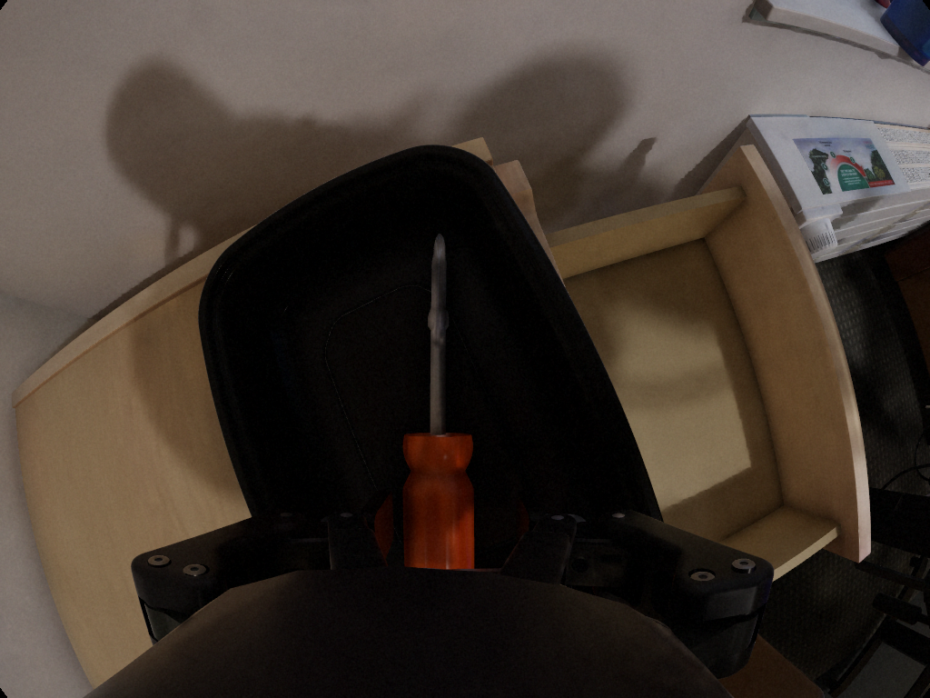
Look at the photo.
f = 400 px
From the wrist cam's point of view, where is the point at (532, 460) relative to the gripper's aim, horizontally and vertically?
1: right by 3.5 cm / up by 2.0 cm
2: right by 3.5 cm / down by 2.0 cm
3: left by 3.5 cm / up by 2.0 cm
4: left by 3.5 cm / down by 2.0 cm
1
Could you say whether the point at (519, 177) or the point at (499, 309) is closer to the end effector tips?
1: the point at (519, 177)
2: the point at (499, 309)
2
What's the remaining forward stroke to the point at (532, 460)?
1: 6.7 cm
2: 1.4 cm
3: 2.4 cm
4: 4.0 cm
2
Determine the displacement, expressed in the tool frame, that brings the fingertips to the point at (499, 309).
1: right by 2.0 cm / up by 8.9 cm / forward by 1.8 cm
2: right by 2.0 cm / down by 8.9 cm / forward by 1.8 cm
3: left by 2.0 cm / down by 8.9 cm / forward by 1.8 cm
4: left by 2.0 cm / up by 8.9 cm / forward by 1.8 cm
1
